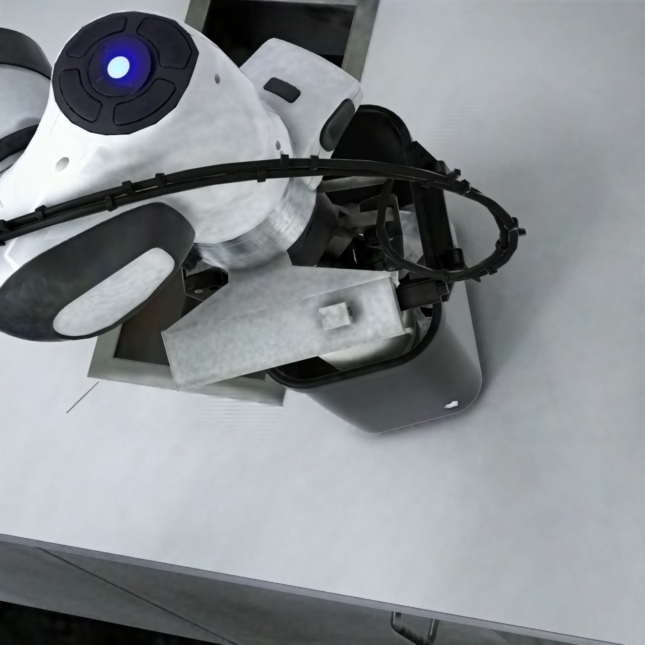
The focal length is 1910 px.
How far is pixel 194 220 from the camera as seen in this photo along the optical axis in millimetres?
982

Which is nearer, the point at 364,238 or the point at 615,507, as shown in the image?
the point at 364,238

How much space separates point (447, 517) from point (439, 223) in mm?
228

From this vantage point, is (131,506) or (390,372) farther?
(131,506)

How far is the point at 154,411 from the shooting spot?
4.769 feet

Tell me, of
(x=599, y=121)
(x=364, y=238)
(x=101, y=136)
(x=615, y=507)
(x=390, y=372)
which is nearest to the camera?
(x=101, y=136)

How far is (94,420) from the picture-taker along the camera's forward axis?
4.815 feet

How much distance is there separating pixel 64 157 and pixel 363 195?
0.497 metres

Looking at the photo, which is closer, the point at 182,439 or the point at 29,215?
the point at 29,215

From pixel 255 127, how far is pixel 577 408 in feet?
1.534

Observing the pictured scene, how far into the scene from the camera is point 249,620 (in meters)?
1.884

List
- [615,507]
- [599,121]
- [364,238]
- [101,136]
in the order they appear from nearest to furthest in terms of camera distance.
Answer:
[101,136], [364,238], [615,507], [599,121]

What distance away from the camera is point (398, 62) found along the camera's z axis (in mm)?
1486

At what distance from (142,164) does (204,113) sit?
1.53 inches

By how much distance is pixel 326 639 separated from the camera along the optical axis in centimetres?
189.3

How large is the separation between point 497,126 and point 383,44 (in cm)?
12.3

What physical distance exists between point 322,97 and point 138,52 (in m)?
0.159

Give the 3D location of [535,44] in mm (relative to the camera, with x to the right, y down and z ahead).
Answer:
(162, -212, 1453)

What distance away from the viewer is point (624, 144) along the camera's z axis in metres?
1.403

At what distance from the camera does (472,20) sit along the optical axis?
1.477 metres

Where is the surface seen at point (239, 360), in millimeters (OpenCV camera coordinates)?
(-46, 21, 1049)

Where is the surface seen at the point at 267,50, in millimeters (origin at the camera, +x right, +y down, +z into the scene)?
(-31, -152, 1067)

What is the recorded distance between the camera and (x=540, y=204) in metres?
1.409
